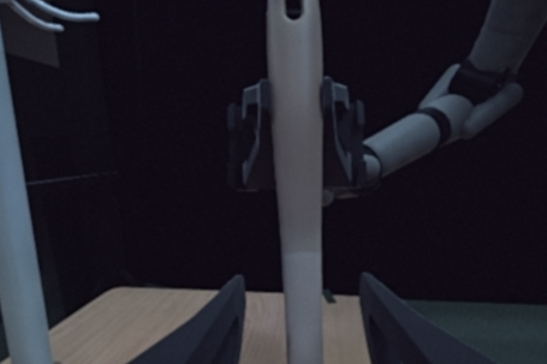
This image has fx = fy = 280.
The gripper-frame vertical offset from the gripper line to the white utensil stand at pixel (6, 196) comes out to 1.2 centimetres up.
Relative to the gripper, the white utensil stand at pixel (6, 196) is on the left.
The TCP, moving up or down in the tool frame to center on the point at (4, 297), needs to go 4.3 centimetres down.
The remaining forward travel before the fingers are even with the white utensil stand at pixel (6, 196) is 5.7 centimetres.
Moving straight along its axis, the tool tip reaches the level of the point at (4, 297) after 3.7 centimetres.
To line up with the point at (4, 297), the gripper must shift left.
The straight-line distance between the gripper tips and the point at (310, 17) is 11.8 centimetres.
The gripper is lined up with the point at (286, 149) once it moves 0.6 centimetres left and 4.8 centimetres up.
